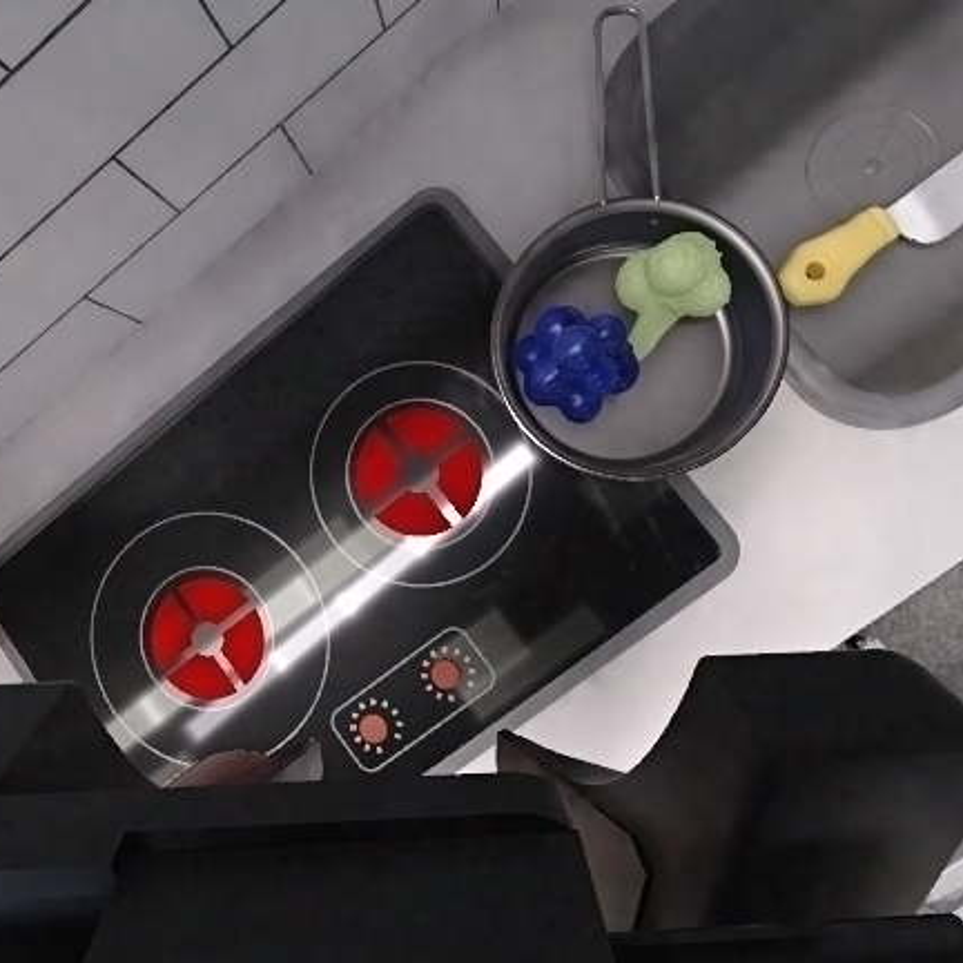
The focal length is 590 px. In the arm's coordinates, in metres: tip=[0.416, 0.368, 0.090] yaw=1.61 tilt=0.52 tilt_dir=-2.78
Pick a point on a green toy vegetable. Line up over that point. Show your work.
Green toy vegetable: at (654, 281)
Going straight down, the gripper lands at: (443, 662)
Gap right in the picture ≈ 0.079 m
Gap up in the picture ≈ 0.137 m
Picture right, in the arm's axes = (cos(yaw), sin(yaw)) = (cos(1.61), sin(1.61)) = (-0.039, 0.999)
Picture up, in the arm's axes = (-sin(yaw), cos(yaw)) = (-0.999, -0.039)
Move = gap right × picture right + gap up × picture up = 0.079 × (-0.039, 0.999) + 0.137 × (-0.999, -0.039) = (-0.140, 0.074) m
New position = tip + move = (0.416, 0.368) + (-0.140, 0.074) = (0.276, 0.442) m
Length of the move = √((-0.140)² + 0.074²) = 0.158 m
Already lined up (within 0.02 m)? 0.158 ≥ 0.02, so no
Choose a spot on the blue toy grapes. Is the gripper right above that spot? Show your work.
Blue toy grapes: at (560, 344)
Going straight down, the gripper lands at: (443, 662)
Gap right in the picture ≈ 0.047 m
Gap up in the picture ≈ 0.115 m
Picture right, in the arm's axes = (cos(yaw), sin(yaw)) = (cos(1.61), sin(1.61)) = (-0.039, 0.999)
Picture up, in the arm's axes = (-sin(yaw), cos(yaw)) = (-0.999, -0.039)
Move = gap right × picture right + gap up × picture up = 0.047 × (-0.039, 0.999) + 0.115 × (-0.999, -0.039) = (-0.117, 0.042) m
New position = tip + move = (0.416, 0.368) + (-0.117, 0.042) = (0.299, 0.410) m
Length of the move = √((-0.117)² + 0.042²) = 0.124 m
Lined up (within 0.02 m)? 0.124 ≥ 0.02, so no
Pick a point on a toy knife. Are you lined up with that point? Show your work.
Toy knife: at (937, 210)
Going straight down, the gripper lands at: (443, 662)
Gap right in the picture ≈ 0.227 m
Gap up in the picture ≈ 0.191 m
Picture right, in the arm's axes = (cos(yaw), sin(yaw)) = (cos(1.61), sin(1.61)) = (-0.039, 0.999)
Picture up, in the arm's axes = (-sin(yaw), cos(yaw)) = (-0.999, -0.039)
Move = gap right × picture right + gap up × picture up = 0.227 × (-0.039, 0.999) + 0.191 × (-0.999, -0.039) = (-0.200, 0.219) m
New position = tip + move = (0.416, 0.368) + (-0.200, 0.219) = (0.216, 0.587) m
Length of the move = √((-0.200)² + 0.219²) = 0.297 m
Lined up (within 0.02 m)? 0.297 ≥ 0.02, so no
